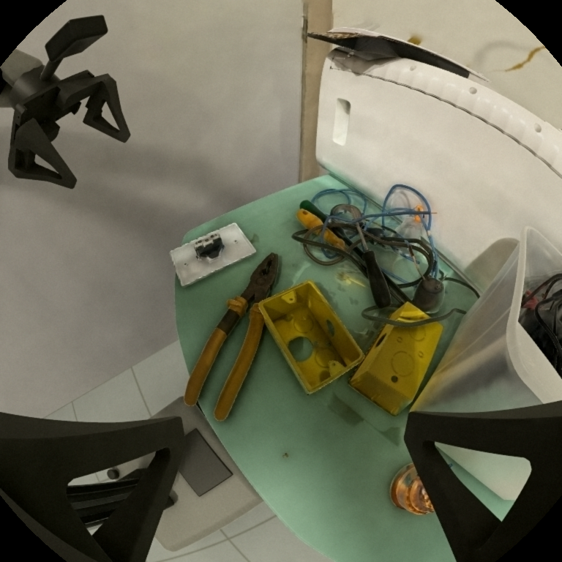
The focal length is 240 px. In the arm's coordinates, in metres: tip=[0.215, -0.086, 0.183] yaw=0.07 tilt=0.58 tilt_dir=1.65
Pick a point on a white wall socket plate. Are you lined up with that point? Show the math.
White wall socket plate: at (226, 244)
Going straight down, the gripper lands at: (288, 434)
Error right in the image ≈ -0.089 m
Error up in the image ≈ 0.259 m
Image right, in the arm's axes = (cos(yaw), sin(yaw)) = (cos(0.07), sin(0.07)) = (0.998, 0.070)
Image up, in the arm's axes = (-sin(yaw), cos(yaw)) = (-0.070, 0.998)
Move = error right × image right + error up × image up = -0.089 × (0.998, 0.070) + 0.259 × (-0.070, 0.998) = (-0.107, 0.252) m
New position = tip + move = (0.215, -0.086) + (-0.107, 0.252) = (0.108, 0.166) m
Length of the move = √((-0.107)² + 0.252²) = 0.274 m
Lined up (within 0.02 m)? 0.274 ≥ 0.02, so no
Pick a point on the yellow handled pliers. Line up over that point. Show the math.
Yellow handled pliers: at (199, 374)
Going straight down, the gripper lands at: (288, 434)
Error right in the image ≈ -0.092 m
Error up in the image ≈ 0.059 m
Image right, in the arm's axes = (cos(yaw), sin(yaw)) = (cos(0.07), sin(0.07)) = (0.998, 0.070)
Image up, in the arm's axes = (-sin(yaw), cos(yaw)) = (-0.070, 0.998)
Move = error right × image right + error up × image up = -0.092 × (0.998, 0.070) + 0.059 × (-0.070, 0.998) = (-0.096, 0.052) m
New position = tip + move = (0.215, -0.086) + (-0.096, 0.052) = (0.119, -0.034) m
Length of the move = √((-0.096)² + 0.052²) = 0.109 m
Already lined up (within 0.02 m)? 0.109 ≥ 0.02, so no
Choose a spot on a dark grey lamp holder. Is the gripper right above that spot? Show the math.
Dark grey lamp holder: at (431, 298)
Going straight down, the gripper lands at: (288, 434)
Error right in the image ≈ 0.184 m
Error up in the image ≈ 0.140 m
Image right, in the arm's axes = (cos(yaw), sin(yaw)) = (cos(0.07), sin(0.07)) = (0.998, 0.070)
Image up, in the arm's axes = (-sin(yaw), cos(yaw)) = (-0.070, 0.998)
Move = error right × image right + error up × image up = 0.184 × (0.998, 0.070) + 0.140 × (-0.070, 0.998) = (0.174, 0.153) m
New position = tip + move = (0.215, -0.086) + (0.174, 0.153) = (0.389, 0.067) m
Length of the move = √(0.174² + 0.153²) = 0.232 m
Lined up (within 0.02 m)? 0.232 ≥ 0.02, so no
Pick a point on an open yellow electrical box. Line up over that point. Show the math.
Open yellow electrical box: at (293, 314)
Going straight down, the gripper lands at: (288, 434)
Error right in the image ≈ 0.008 m
Error up in the image ≈ 0.140 m
Image right, in the arm's axes = (cos(yaw), sin(yaw)) = (cos(0.07), sin(0.07)) = (0.998, 0.070)
Image up, in the arm's axes = (-sin(yaw), cos(yaw)) = (-0.070, 0.998)
Move = error right × image right + error up × image up = 0.008 × (0.998, 0.070) + 0.140 × (-0.070, 0.998) = (-0.002, 0.140) m
New position = tip + move = (0.215, -0.086) + (-0.002, 0.140) = (0.213, 0.054) m
Length of the move = √((-0.002)² + 0.140²) = 0.140 m
Already lined up (within 0.02 m)? 0.140 ≥ 0.02, so no
